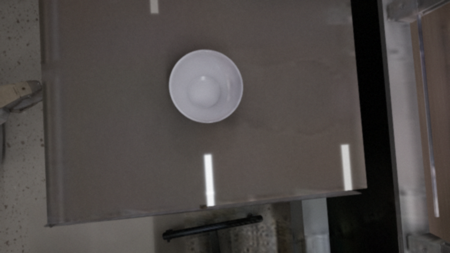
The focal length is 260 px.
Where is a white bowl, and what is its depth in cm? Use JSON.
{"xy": [212, 95], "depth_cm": 51.6}
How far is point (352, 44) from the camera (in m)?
0.58
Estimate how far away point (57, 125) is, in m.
0.47
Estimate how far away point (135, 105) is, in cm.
49.9
